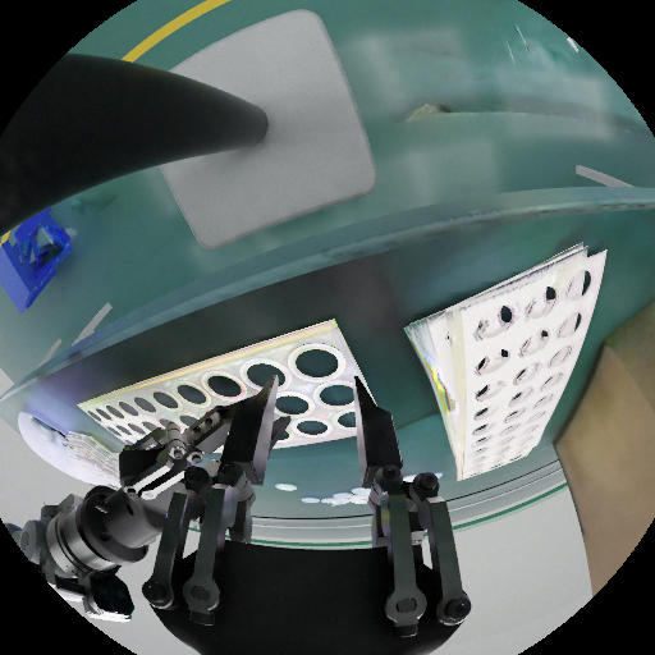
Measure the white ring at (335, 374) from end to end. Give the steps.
True span ≈ 3.3 cm
Opposite edges: (288, 363), (345, 363)
Apparent span = 345 − 288 = 57 px
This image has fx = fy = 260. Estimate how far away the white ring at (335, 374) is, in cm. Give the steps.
Distance = focal length × true span ÷ apparent span = 260 × 3.3 ÷ 57 = 15.1 cm
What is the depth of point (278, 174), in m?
0.590
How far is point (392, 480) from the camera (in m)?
0.073
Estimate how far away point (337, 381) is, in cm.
16.0
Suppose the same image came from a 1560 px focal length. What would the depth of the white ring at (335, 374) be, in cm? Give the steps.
Distance = focal length × true span ÷ apparent span = 1560 × 3.3 ÷ 57 = 90.3 cm
